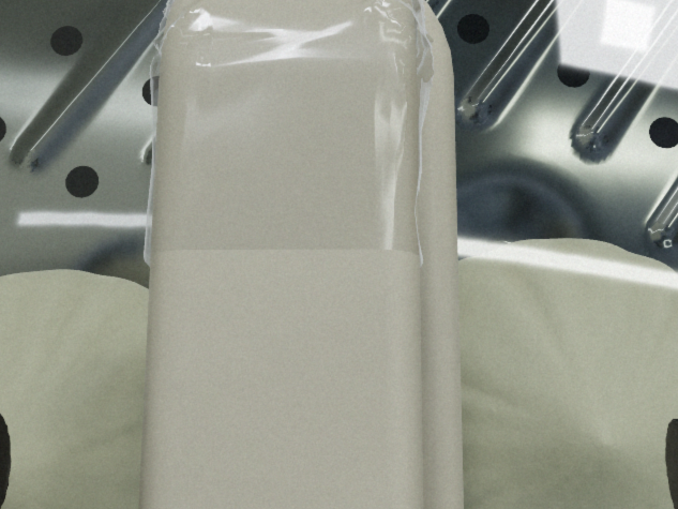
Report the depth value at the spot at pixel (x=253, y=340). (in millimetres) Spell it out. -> Eighty-six millimetres.
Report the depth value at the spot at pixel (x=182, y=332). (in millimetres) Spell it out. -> Eighty-six millimetres.
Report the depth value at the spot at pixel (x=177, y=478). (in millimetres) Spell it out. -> Eighty-four millimetres.
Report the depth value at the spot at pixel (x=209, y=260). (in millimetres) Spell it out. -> Eighty-eight millimetres.
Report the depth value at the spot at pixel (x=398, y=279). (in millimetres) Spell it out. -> Eighty-seven millimetres.
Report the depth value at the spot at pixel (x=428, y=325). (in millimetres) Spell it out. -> One hundred twenty-two millimetres.
